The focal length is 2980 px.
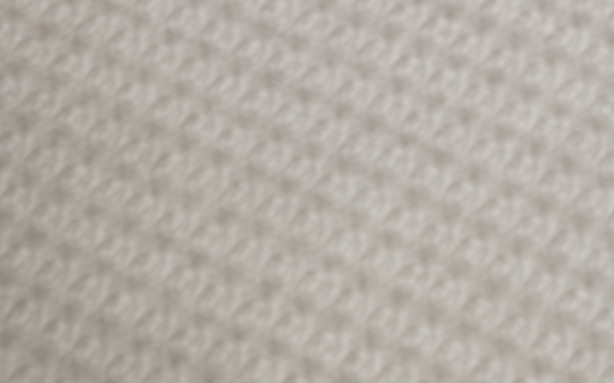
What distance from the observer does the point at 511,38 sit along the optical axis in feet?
2.112

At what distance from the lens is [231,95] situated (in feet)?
2.070

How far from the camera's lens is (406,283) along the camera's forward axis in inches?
24.12

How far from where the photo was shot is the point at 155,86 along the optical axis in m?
0.630

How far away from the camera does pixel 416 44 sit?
641mm

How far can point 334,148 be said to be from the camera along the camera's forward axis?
627mm

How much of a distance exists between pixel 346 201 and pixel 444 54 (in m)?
0.043

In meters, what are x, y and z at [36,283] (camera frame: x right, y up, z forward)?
(-0.055, -0.019, 0.605)

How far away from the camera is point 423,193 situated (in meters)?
0.623

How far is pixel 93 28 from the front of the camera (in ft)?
2.087

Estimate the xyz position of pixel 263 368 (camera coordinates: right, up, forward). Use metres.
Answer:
(-0.009, -0.036, 0.600)

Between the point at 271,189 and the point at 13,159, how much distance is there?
0.054 meters

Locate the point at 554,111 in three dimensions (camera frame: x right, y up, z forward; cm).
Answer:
(5.3, 1.7, 63.6)

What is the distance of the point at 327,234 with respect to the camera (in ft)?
2.023
